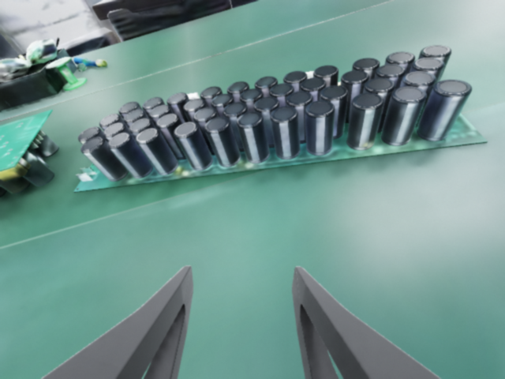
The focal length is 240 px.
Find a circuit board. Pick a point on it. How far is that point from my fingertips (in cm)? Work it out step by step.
Where the fingertips would meet: at (243, 277), depth ~ 10.5 cm
Circuit board: at (369, 119), depth ~ 27.9 cm
Ahead = object depth - fingertip depth = 27.9 - 10.5 = 17.4 cm
Right of the fingertips ~ 14.2 cm
Down from the fingertips ~ -12.1 cm
Straight-line distance = sqrt(ahead**2 + right**2 + down**2) = sqrt(17.4**2 + 14.2**2 + (-12.1)**2) = 25.5 cm
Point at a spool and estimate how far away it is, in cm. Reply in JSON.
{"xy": [64, 71], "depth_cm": 68.3}
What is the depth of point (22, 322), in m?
0.260
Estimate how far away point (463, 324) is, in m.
0.185
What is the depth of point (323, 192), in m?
0.290
